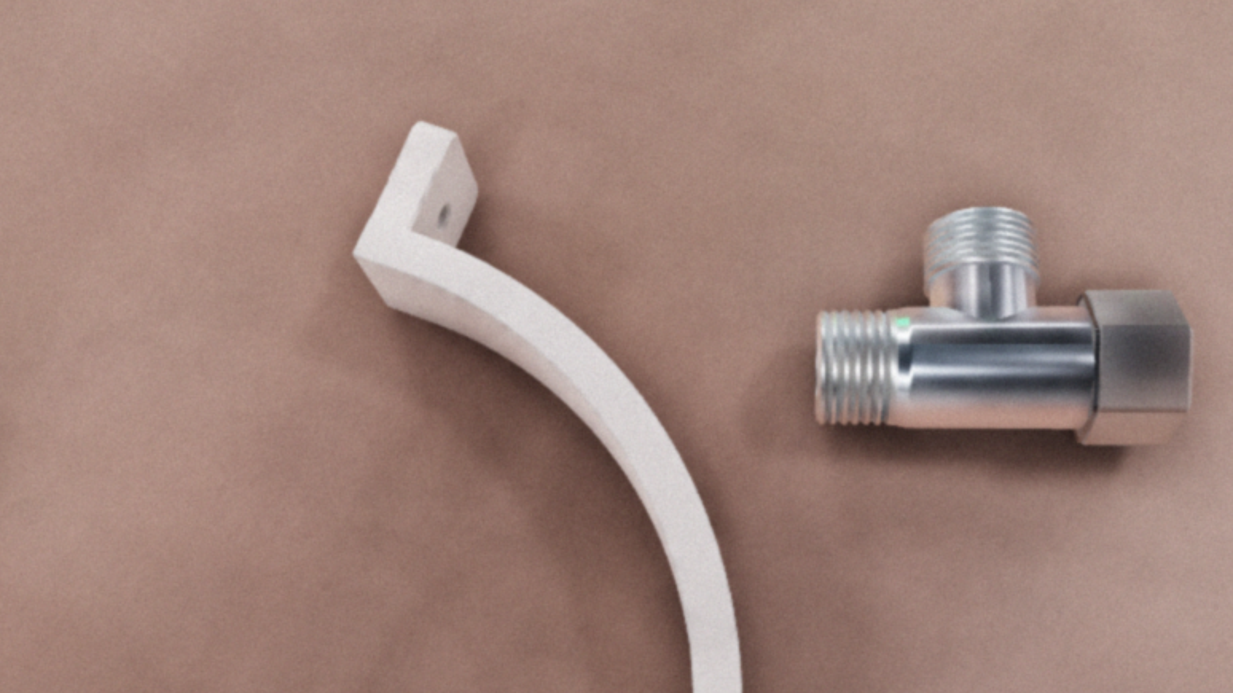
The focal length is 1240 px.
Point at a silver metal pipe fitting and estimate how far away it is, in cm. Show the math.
Pixel: (923, 375)
Endpoints: (998, 428), (1015, 210)
Span in the image = √((1015 − 998)² + (428 − 210)²) = 219 px
Actual span ≈ 3.7 cm
Depth = focal length × actual span / span in the image = 1240 × 3.7 / 219 = 20.9 cm
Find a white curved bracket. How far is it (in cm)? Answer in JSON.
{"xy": [481, 298], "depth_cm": 20.0}
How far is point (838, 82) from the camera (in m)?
0.24
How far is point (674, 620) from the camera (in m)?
0.21
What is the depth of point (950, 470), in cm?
21.6
